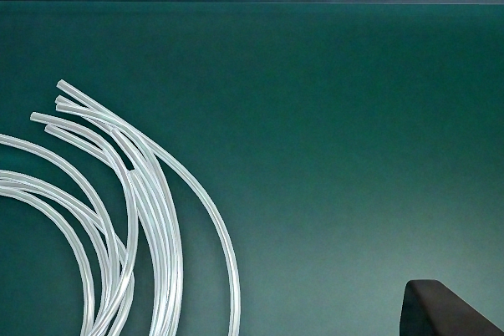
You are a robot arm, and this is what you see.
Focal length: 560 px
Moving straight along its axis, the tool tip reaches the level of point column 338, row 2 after 10.8 inches.
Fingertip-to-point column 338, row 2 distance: 10.9 inches.
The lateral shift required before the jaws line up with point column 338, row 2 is 2.0 inches right.
